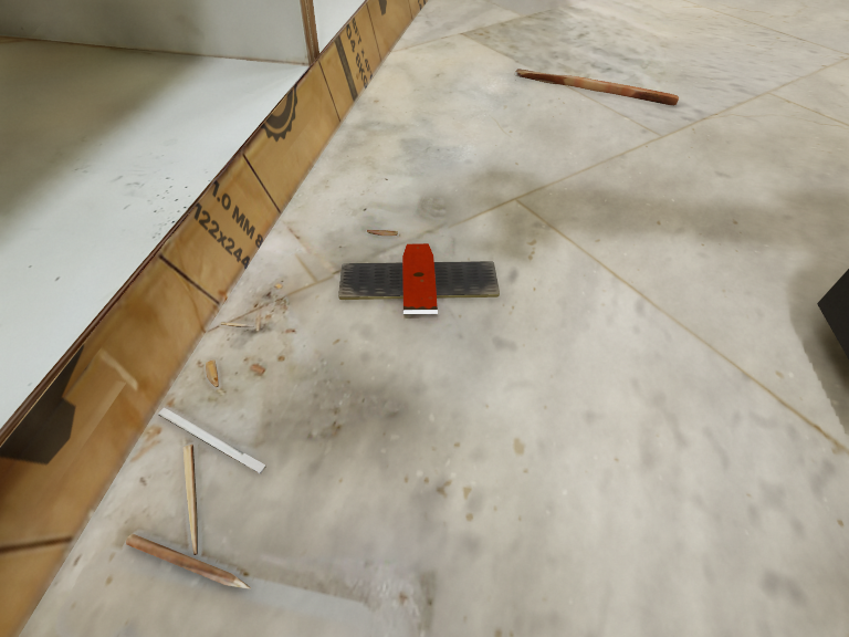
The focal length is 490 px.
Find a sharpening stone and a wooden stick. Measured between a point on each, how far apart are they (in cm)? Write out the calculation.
Sharpening stone: pixel (358, 280), depth ~ 51.4 cm
Wooden stick: pixel (561, 81), depth ~ 83.7 cm
Difference across the image ~ 47.5 cm
Depth difference = 83.7 - 51.4 = 32.3 cm
Straight-line distance = sqrt(difference across the image**2 + depth difference**2) = sqrt(47.5**2 + 32.3**2) = 57.4 cm
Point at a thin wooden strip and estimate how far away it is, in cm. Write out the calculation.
Pixel: (187, 457)
Edge pixels: (188, 445), (194, 555)
Size in the image = sqrt((194 - 188)**2 + (555 - 445)**2) = 110 px
True size ~ 8.5 cm
Depth = focal length * true size / size in the image = 490 * 8.5 / 110 = 37.9 cm
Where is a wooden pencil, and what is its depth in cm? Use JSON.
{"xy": [187, 560], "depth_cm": 33.2}
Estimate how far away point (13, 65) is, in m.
0.61
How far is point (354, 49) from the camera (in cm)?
75.6
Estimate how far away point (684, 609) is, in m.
0.32
